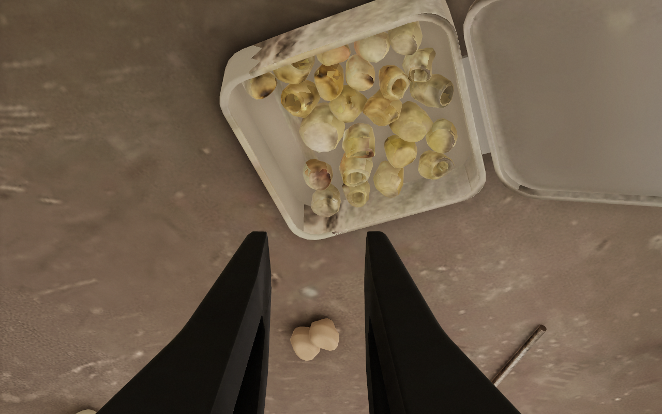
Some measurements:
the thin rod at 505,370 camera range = 26 centimeters
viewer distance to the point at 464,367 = 8 centimeters
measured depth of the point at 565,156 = 17 centimeters
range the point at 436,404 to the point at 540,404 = 24 centimeters
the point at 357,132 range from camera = 18 centimeters
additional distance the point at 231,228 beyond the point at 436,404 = 14 centimeters
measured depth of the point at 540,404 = 29 centimeters
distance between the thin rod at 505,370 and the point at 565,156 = 12 centimeters
